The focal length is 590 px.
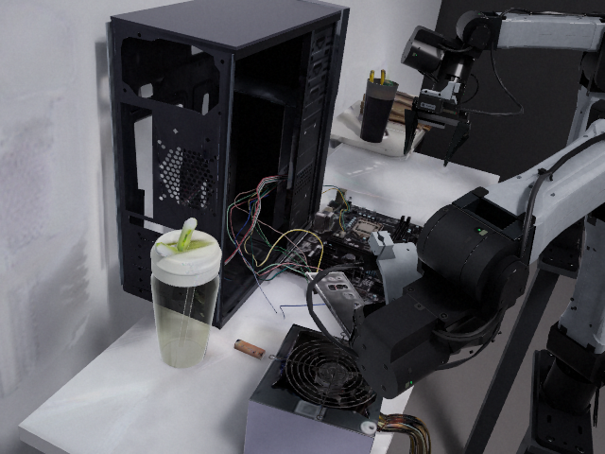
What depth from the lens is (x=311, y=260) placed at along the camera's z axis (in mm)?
1052

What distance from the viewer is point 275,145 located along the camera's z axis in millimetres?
1121

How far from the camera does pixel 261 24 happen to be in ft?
2.636

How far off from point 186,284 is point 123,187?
0.210 m

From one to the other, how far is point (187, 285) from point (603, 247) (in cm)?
47.8

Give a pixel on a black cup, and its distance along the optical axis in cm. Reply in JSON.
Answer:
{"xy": [376, 121], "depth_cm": 155.9}

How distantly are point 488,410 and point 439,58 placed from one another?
910 millimetres

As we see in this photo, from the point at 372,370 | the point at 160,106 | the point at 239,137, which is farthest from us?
the point at 239,137

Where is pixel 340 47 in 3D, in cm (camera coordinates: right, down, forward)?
(6.7, -31.2, 102.6)

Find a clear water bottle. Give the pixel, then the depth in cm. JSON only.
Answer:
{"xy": [173, 307], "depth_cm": 73.9}

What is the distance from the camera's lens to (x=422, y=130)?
173.1cm

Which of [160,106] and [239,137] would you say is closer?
[160,106]

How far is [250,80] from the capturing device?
3.478 ft

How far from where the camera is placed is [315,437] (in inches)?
25.80

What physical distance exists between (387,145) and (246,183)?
55.0 centimetres

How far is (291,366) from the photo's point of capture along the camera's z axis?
0.711m

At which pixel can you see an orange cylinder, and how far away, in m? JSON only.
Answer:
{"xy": [247, 346], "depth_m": 0.848}

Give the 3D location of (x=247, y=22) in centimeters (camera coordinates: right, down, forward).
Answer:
(-7.5, -27.9, 80.2)

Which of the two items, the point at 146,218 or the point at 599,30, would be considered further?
the point at 599,30

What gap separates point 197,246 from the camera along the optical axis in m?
0.740
